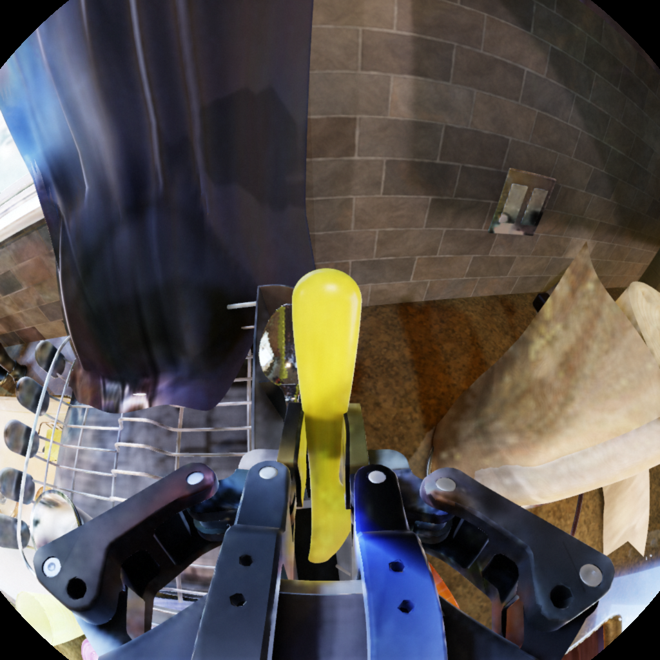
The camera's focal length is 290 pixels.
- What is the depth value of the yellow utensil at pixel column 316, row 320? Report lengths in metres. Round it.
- 0.09 metres.
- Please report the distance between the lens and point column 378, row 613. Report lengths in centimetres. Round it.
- 3 centimetres.
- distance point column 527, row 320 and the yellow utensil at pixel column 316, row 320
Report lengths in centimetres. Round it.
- 51 centimetres.
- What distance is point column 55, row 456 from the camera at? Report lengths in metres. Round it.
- 0.32 metres.
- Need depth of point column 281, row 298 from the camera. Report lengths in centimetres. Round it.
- 29 centimetres.
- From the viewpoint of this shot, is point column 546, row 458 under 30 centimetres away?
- Yes.
